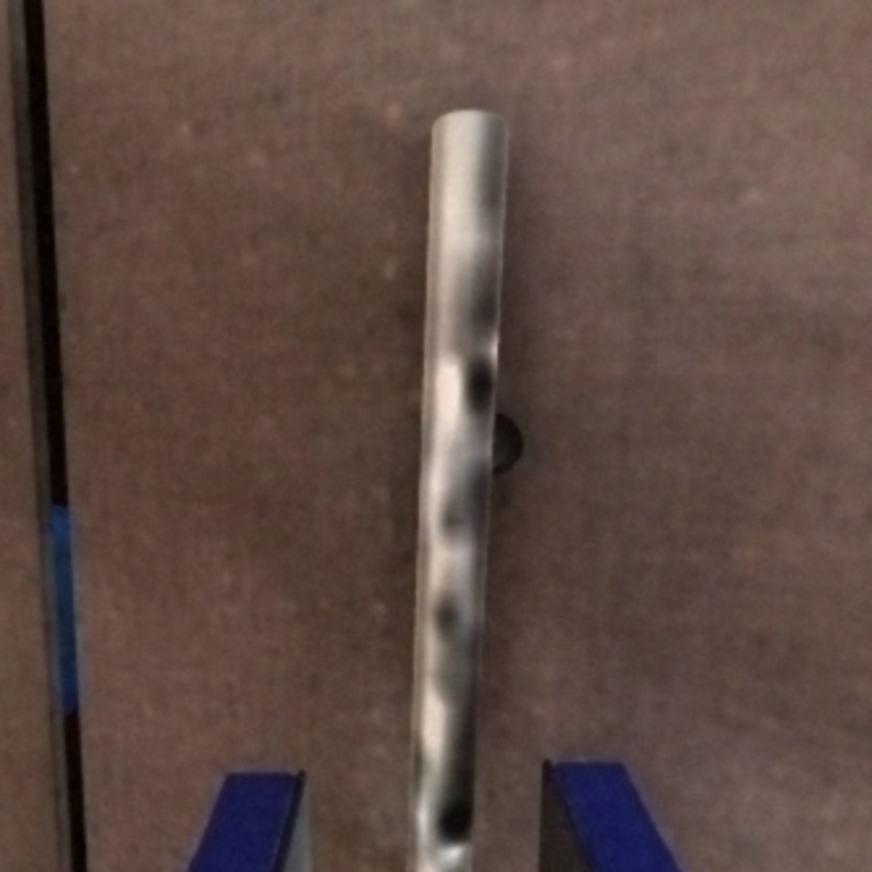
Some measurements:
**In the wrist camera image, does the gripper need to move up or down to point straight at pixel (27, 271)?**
Up

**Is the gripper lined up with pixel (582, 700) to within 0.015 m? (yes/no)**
No

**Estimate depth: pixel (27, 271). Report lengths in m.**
0.138 m

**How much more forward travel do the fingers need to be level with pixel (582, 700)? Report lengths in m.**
0.016 m

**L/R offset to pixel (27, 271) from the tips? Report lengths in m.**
Left by 0.089 m

